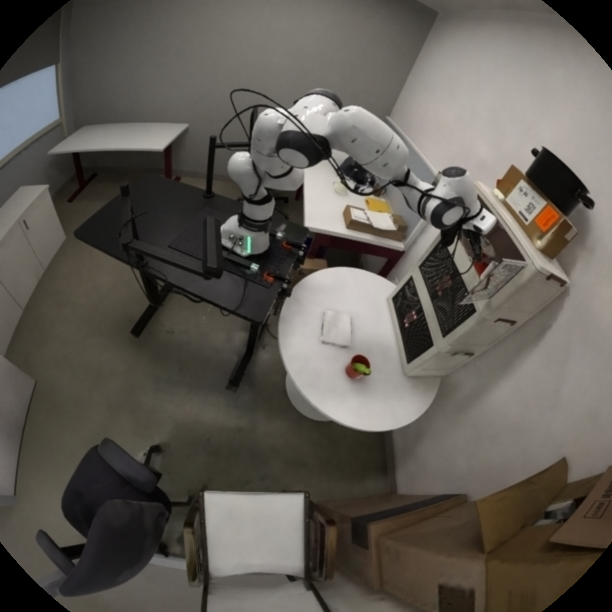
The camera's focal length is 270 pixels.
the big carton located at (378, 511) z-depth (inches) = 37
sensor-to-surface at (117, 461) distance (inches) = 26
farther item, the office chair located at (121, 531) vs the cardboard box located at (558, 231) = cardboard box
